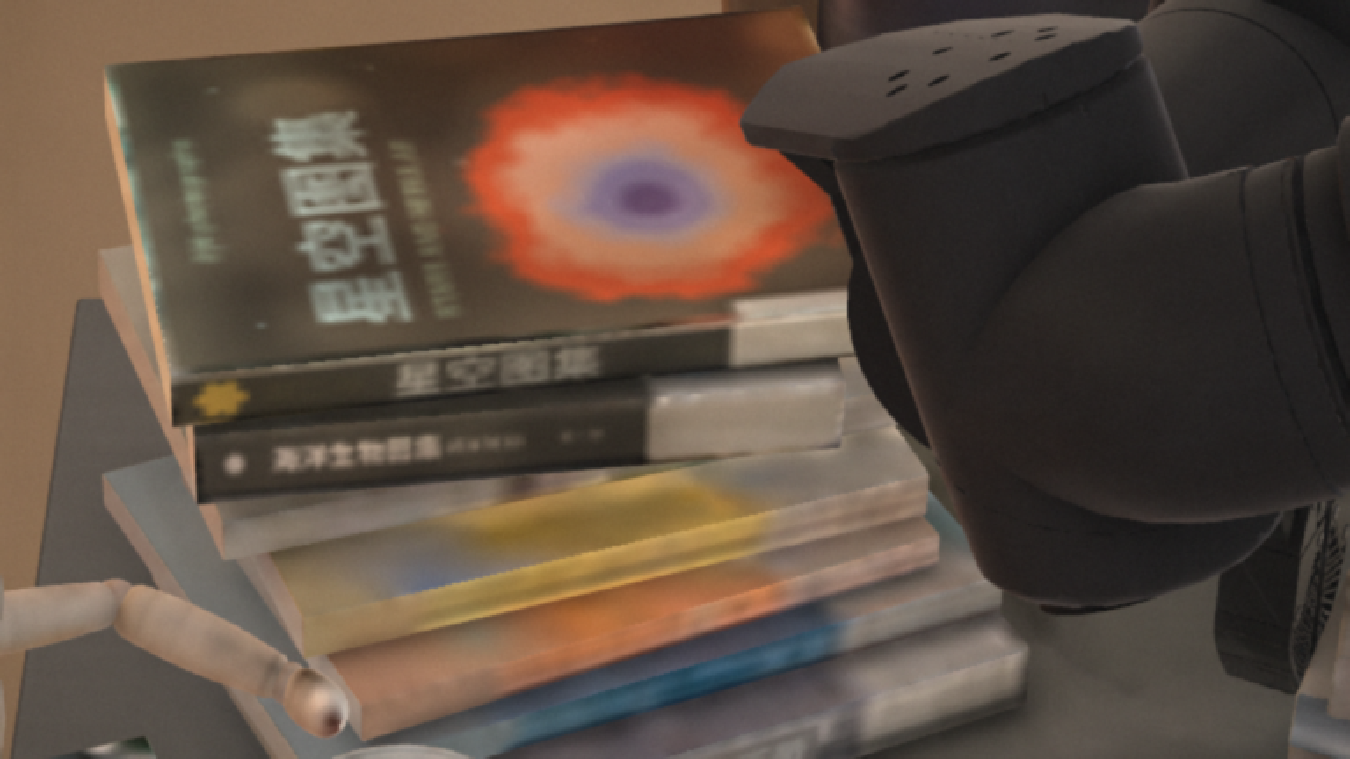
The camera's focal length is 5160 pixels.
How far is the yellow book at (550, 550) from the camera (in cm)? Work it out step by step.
True span ≈ 21.8 cm
Endpoints: (276, 607), (928, 474)
Apparent span = √((928 - 276)² + (607 - 474)²) = 665 px
Distance = focal length × true span / apparent span = 5160 × 21.8 / 665 = 169.2 cm
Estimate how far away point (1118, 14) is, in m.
2.209
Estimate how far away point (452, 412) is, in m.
1.577
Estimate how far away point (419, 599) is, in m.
1.609
